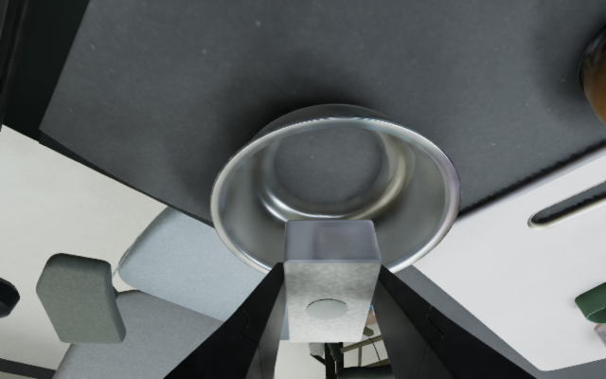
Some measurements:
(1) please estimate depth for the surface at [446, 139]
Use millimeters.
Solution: Roughly 194 millimeters
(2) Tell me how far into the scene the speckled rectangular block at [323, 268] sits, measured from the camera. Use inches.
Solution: Roughly 4.7 inches
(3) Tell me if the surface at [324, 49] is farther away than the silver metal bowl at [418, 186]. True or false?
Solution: False
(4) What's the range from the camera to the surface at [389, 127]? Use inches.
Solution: Roughly 5.3 inches
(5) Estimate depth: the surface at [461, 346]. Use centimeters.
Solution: Roughly 8.6 centimeters
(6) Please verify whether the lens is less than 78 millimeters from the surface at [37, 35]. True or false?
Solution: False
